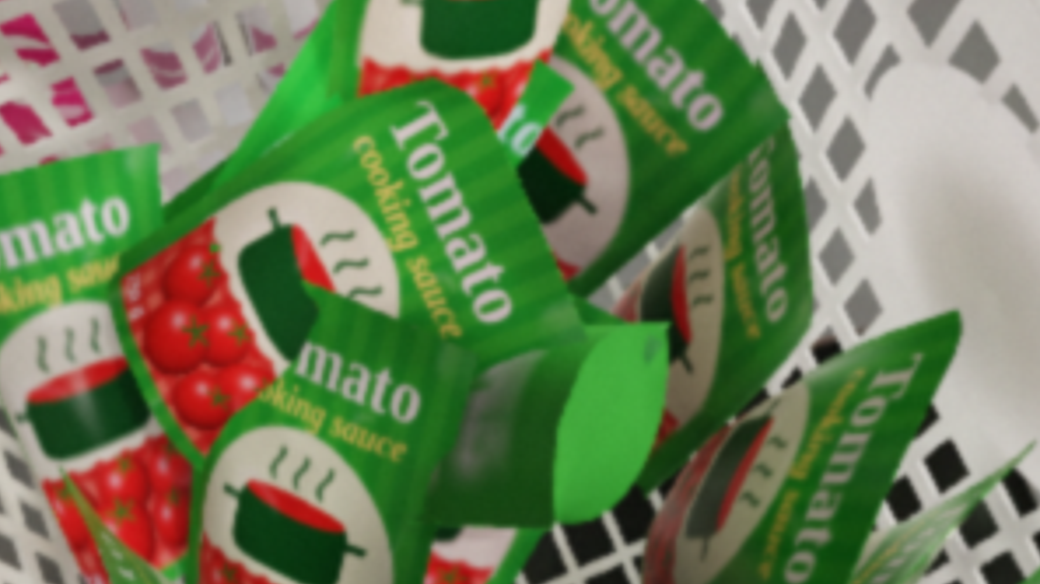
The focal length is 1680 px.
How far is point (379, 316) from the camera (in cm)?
58.3
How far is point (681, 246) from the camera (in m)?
0.629
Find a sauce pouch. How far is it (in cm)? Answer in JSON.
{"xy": [194, 319], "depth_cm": 60.4}
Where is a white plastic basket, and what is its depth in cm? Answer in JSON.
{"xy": [936, 155], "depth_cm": 49.7}
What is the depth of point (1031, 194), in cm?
45.8
